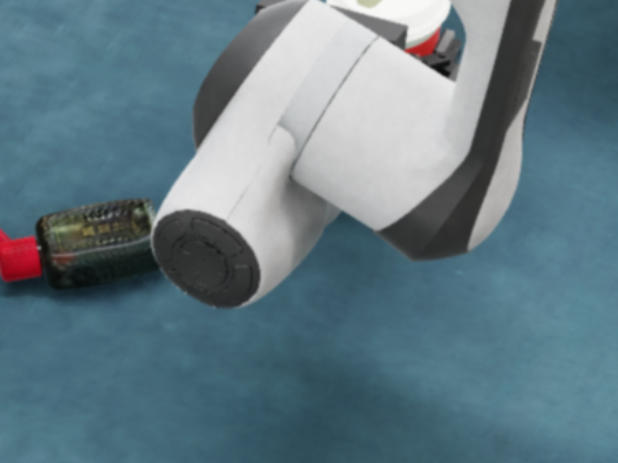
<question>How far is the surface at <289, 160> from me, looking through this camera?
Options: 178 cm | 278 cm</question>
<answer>178 cm</answer>
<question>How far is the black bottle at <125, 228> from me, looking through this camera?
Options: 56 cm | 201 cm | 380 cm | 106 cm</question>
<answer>201 cm</answer>
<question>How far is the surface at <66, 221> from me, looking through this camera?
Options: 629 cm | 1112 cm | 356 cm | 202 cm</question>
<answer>202 cm</answer>
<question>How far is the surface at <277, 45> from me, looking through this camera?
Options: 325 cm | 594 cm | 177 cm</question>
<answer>177 cm</answer>
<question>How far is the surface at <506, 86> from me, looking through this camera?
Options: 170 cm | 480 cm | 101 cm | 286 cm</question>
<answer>170 cm</answer>
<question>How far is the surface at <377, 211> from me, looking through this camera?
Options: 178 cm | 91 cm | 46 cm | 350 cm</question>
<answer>178 cm</answer>
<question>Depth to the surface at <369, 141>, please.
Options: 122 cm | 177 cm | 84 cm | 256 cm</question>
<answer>177 cm</answer>
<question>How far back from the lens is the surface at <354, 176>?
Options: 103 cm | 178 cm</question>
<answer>178 cm</answer>
